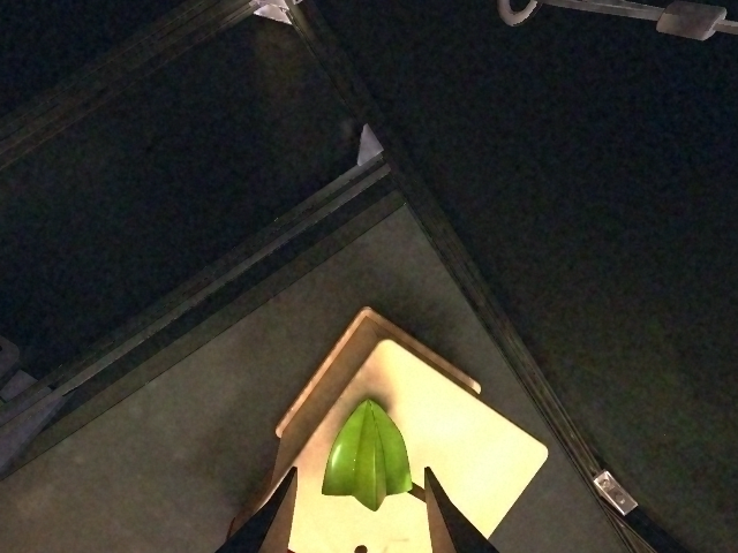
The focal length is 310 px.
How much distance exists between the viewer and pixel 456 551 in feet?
0.385

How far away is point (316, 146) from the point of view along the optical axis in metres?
0.283

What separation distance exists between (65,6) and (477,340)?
1.318 ft

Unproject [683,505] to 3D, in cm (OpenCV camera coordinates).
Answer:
(24.0, 17.5, 24.0)

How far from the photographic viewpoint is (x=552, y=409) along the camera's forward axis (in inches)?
13.02

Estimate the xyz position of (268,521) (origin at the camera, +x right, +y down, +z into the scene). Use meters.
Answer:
(-0.042, 0.102, 0.131)

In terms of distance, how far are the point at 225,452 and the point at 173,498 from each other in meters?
0.064

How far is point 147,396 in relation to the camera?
0.928 feet

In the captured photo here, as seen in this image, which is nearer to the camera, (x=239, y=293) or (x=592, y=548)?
(x=239, y=293)

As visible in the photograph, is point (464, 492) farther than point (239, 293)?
No

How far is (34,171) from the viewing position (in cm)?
25.4

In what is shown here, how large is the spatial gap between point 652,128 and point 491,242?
5.85 inches

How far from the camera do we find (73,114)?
242 mm

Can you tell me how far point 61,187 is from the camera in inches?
10.16

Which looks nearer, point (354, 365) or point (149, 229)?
point (354, 365)

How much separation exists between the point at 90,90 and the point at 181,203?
97 millimetres

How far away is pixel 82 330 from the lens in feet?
0.892
